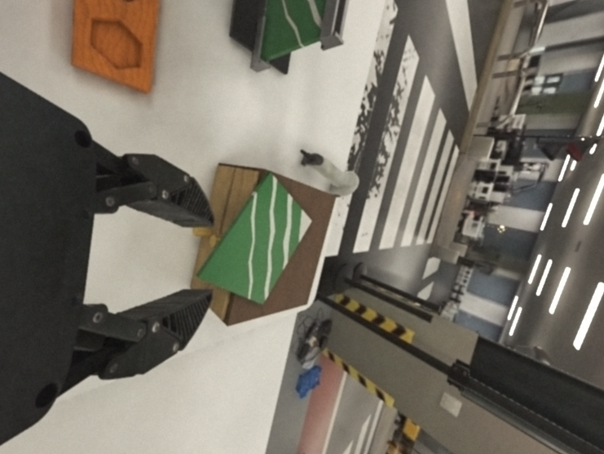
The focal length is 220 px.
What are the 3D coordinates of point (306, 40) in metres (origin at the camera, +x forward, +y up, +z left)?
(0.272, 0.230, -0.003)

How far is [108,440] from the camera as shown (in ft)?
1.264

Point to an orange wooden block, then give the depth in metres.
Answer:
(109,20), 0.223 metres

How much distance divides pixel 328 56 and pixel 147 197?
52.6cm

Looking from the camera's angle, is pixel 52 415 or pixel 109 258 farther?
pixel 52 415

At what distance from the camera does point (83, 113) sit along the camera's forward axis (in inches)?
9.25

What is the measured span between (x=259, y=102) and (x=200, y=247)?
0.268 m

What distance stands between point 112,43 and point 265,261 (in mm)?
297

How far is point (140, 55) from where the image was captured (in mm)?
246

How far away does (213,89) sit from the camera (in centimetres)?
32.5

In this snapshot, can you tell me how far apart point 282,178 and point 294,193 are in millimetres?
34

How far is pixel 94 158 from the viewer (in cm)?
6.9

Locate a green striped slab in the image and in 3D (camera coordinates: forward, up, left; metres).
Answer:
(271, 229), at (0.307, -0.002, 0.043)

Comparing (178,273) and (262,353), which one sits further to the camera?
(262,353)

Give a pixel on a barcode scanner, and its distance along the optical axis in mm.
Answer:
(329,170), 488 mm

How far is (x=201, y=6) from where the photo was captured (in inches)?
11.35

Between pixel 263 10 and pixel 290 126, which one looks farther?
pixel 290 126

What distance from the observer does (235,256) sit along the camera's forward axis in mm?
273

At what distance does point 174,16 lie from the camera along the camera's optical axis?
270 millimetres

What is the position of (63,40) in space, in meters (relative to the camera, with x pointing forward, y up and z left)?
(0.212, 0.184, 0.236)
